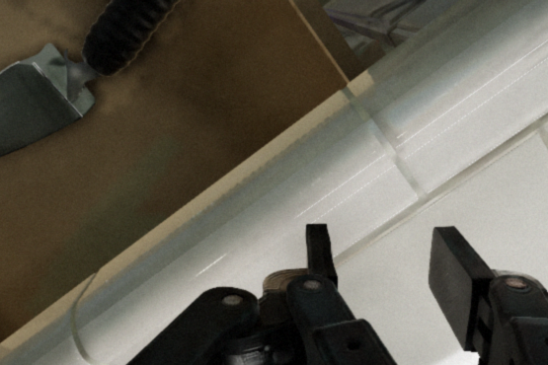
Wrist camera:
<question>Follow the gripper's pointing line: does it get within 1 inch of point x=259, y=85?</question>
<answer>no</answer>
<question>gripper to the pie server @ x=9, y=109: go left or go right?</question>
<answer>left</answer>
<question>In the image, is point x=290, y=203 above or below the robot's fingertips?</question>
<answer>above</answer>
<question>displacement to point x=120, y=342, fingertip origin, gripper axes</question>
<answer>3.9 inches left / 2.2 inches down / 1.3 inches forward</answer>
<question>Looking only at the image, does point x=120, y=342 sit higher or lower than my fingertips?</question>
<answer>lower</answer>
